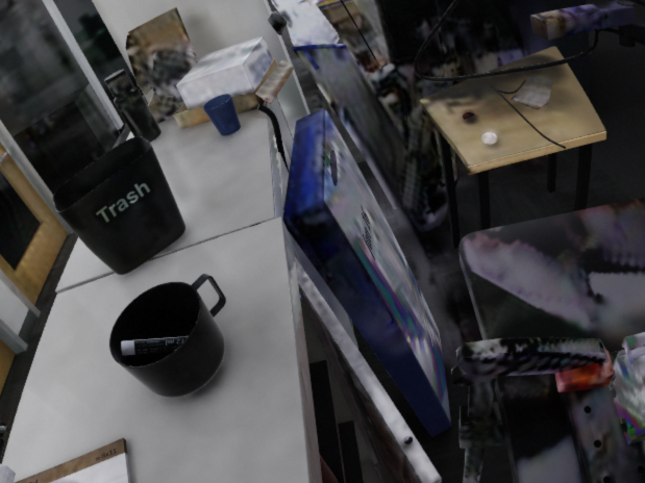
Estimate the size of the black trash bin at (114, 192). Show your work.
Actual size: about 17.1 cm
Opposite edges: (80, 238), (166, 179)
Apparent size = sqrt((166 - 80)^2 + (238 - 179)^2) = 104 px
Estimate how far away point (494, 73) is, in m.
0.51
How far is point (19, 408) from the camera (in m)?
0.63
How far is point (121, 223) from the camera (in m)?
0.70
